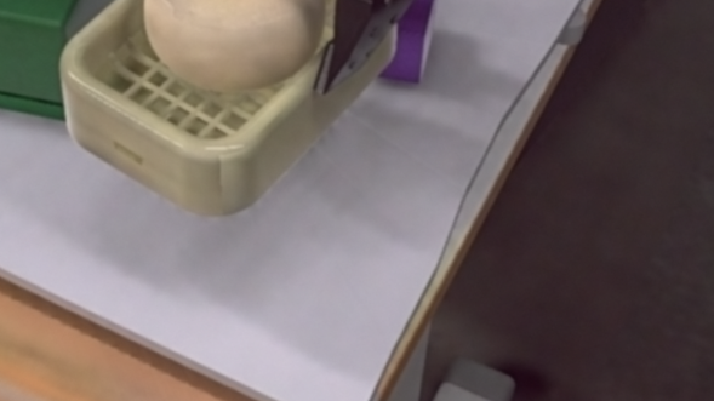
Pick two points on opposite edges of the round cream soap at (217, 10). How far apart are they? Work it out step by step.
Physical size ≈ 6.6 cm
Opposite edges: (144, 10), (326, 10)
Size in the image = 326 - 144 = 182 px
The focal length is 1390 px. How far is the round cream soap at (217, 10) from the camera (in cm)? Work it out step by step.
Depth = focal length * physical size / size in the image = 1390 * 6.6 / 182 = 50.4 cm
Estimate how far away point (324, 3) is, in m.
0.506
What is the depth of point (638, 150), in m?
1.387
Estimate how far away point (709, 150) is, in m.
1.386
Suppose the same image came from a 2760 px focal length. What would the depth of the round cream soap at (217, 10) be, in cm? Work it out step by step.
Depth = focal length * physical size / size in the image = 2760 * 6.6 / 182 = 100.1 cm
